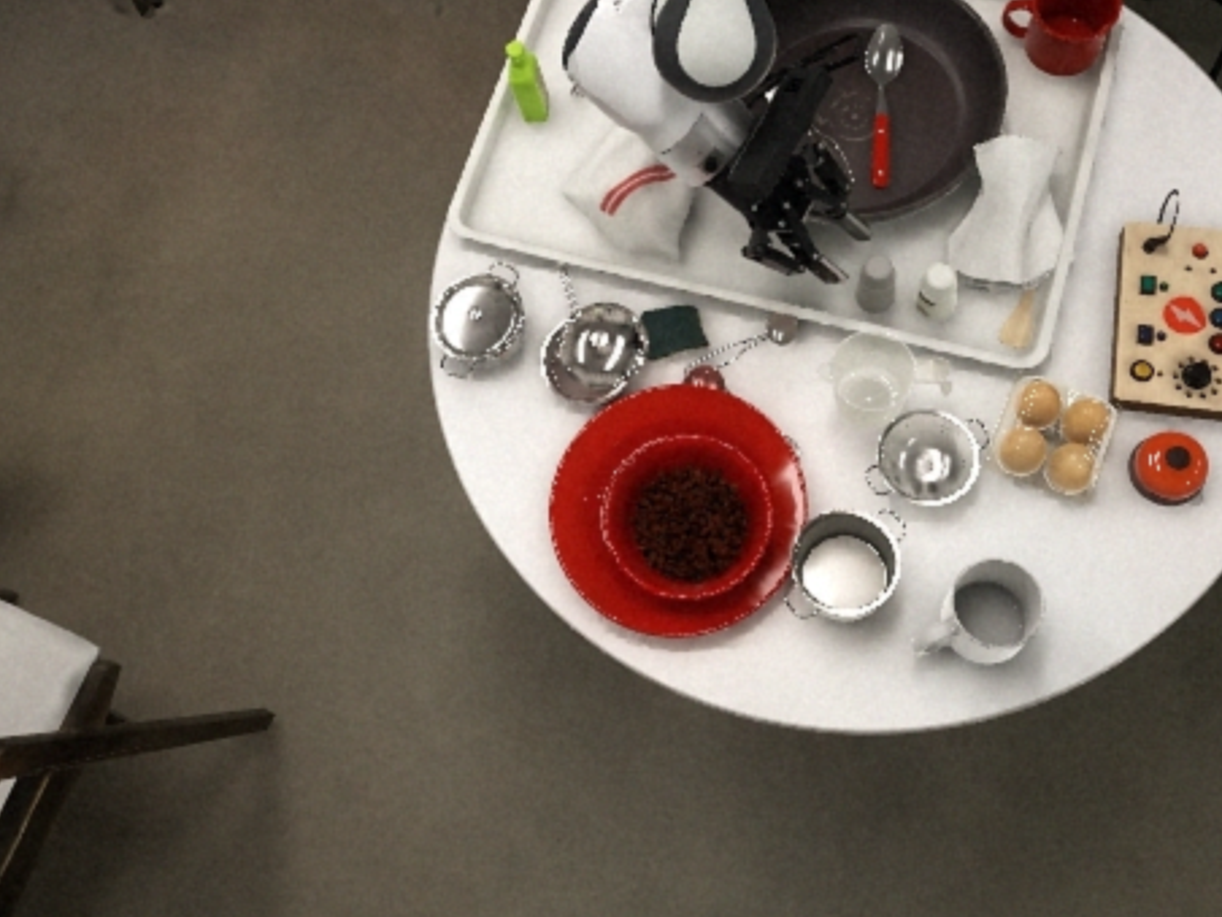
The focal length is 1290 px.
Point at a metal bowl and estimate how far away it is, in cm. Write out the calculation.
Position in the image: (928, 485)
Edge pixels: (878, 445), (978, 469)
Apparent span = √((978 − 878)² + (469 − 445)²) = 103 px
Physical span ≈ 9.7 cm
Depth = focal length × physical span ÷ apparent span = 1290 × 9.7 ÷ 103 = 121.5 cm
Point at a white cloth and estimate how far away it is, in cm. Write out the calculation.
Position in the image: (1012, 171)
Edge pixels: (991, 292), (1032, 140)
Apparent span = √((1032 − 991)² + (292 − 140)²) = 157 px
Physical span ≈ 15.7 cm
Depth = focal length × physical span ÷ apparent span = 1290 × 15.7 ÷ 157 = 129.0 cm
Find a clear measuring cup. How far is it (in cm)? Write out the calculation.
Position in the image: (863, 358)
Edge pixels: (865, 330), (902, 408)
Apparent span = √((902 − 865)² + (408 − 330)²) = 86 px
Physical span ≈ 8.4 cm
Depth = focal length × physical span ÷ apparent span = 1290 × 8.4 ÷ 86 = 126.0 cm
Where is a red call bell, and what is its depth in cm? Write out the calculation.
Position in the image: (1171, 469)
Edge pixels: (1167, 430), (1167, 505)
Apparent span = 505 − 430 = 75 px
Physical span ≈ 7.2 cm
Depth = focal length × physical span ÷ apparent span = 1290 × 7.2 ÷ 75 = 123.8 cm
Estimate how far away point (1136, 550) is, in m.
1.233
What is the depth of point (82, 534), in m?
2.184
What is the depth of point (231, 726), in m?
1.890
